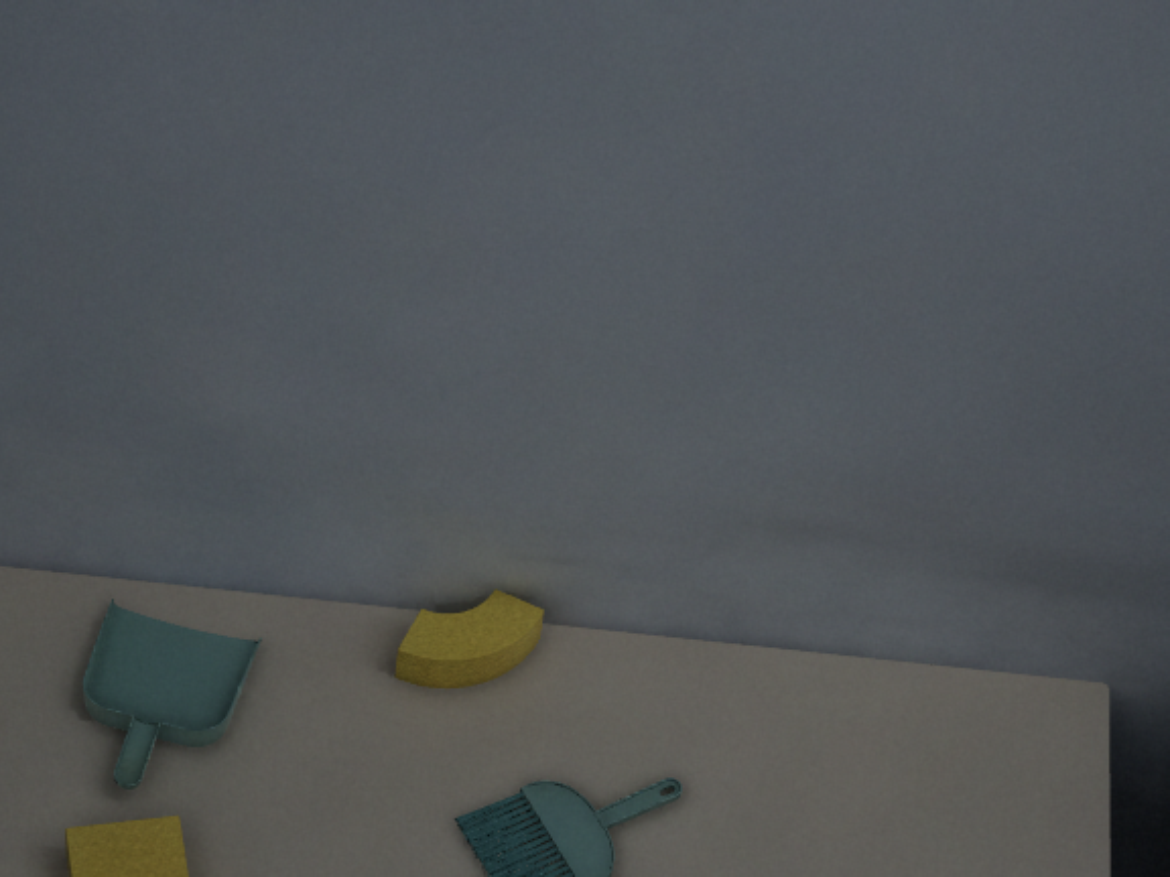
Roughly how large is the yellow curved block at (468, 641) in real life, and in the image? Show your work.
True span ≈ 13.6 cm
Edge pixels: (396, 661), (542, 622)
Span in pixels = sqrt((542 - 396)^2 + (661 - 622)^2) = 151 px
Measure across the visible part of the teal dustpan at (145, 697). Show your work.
True span ≈ 14.0 cm
Edge pixels: (83, 677), (227, 725)
Span in pixels = sqrt((227 - 83)^2 + (725 - 677)^2) = 152 px
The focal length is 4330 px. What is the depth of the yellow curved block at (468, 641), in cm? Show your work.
Depth = focal length * true span / span in pixels = 4330 * 13.6 / 151 = 390.0 cm
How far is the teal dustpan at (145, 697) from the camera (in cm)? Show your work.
Depth = focal length * true span / span in pixels = 4330 * 14.0 / 152 = 398.8 cm
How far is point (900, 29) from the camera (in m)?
3.209
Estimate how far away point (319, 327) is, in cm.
358.3
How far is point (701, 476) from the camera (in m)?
3.709
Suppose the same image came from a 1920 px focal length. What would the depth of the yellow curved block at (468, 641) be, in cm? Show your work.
Depth = focal length * true span / span in pixels = 1920 * 13.6 / 151 = 172.9 cm
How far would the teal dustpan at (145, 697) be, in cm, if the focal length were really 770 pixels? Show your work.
Depth = focal length * true span / span in pixels = 770 * 14.0 / 152 = 70.9 cm
